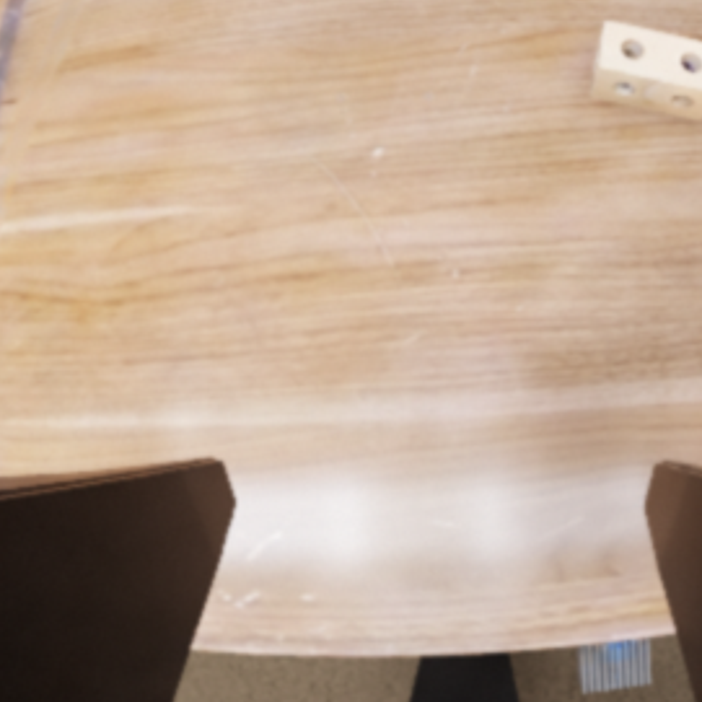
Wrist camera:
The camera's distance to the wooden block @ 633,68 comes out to 29 centimetres.
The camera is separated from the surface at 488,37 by 34 centimetres.
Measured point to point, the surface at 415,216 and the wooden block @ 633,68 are 13 centimetres apart.
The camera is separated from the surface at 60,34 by 39 centimetres.
